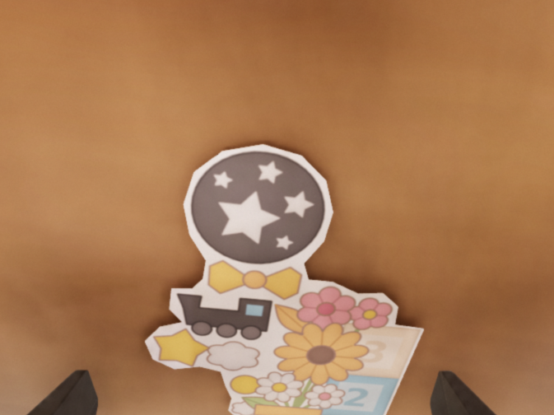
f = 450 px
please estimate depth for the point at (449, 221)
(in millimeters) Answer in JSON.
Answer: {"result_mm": 102}
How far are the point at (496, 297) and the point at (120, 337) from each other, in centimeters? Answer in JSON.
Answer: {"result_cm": 10.0}
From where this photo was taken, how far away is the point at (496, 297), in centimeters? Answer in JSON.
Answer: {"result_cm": 11.5}
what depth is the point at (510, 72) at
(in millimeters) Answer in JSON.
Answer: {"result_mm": 84}
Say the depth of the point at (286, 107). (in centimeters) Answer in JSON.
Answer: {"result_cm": 8.8}
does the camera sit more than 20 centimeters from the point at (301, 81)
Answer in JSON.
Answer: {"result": false}
